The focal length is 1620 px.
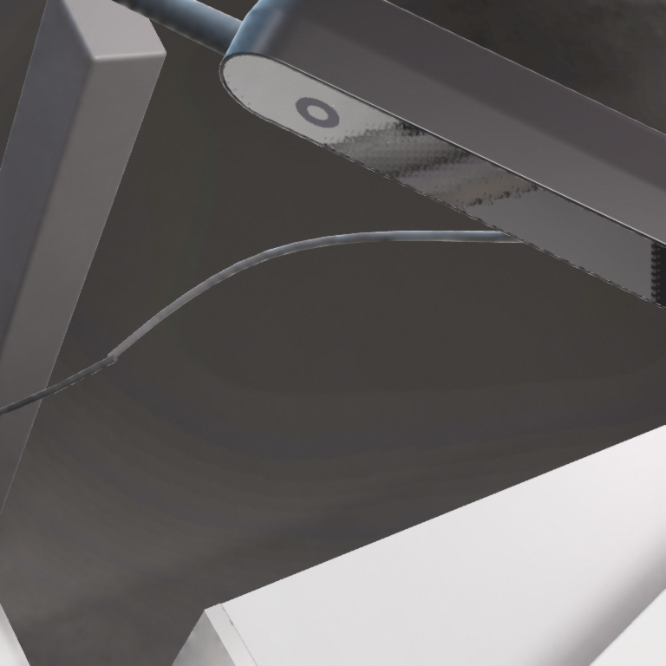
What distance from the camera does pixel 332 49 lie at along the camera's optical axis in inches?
15.78

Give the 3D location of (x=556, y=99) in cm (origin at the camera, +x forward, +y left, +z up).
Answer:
(41.2, -5.7, 5.9)

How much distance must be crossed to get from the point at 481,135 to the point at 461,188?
19 mm

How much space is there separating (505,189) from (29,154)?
2.709 feet

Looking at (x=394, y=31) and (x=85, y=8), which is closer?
(x=394, y=31)

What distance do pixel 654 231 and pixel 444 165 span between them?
5.5cm

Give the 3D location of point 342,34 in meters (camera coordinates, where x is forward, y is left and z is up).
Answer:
(0.403, -0.002, 0.074)

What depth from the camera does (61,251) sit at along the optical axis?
1227 mm

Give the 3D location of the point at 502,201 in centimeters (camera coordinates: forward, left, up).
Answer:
(41.4, -4.3, 3.4)

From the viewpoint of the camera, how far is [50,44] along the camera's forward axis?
1.120m

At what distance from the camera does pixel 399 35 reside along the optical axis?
1.339ft

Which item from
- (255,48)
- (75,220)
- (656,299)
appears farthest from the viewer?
(75,220)

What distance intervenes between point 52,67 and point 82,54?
0.054 metres

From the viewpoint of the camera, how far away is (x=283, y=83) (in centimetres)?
40.6

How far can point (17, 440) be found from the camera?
143.3cm

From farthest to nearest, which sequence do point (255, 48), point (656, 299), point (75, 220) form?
point (75, 220)
point (656, 299)
point (255, 48)

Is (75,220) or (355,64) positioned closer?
(355,64)

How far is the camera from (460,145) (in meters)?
0.399

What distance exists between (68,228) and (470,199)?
0.822 metres

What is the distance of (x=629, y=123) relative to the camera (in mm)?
414

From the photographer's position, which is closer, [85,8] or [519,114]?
[519,114]

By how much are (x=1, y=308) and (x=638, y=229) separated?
37.33 inches

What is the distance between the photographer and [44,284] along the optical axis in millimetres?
1253
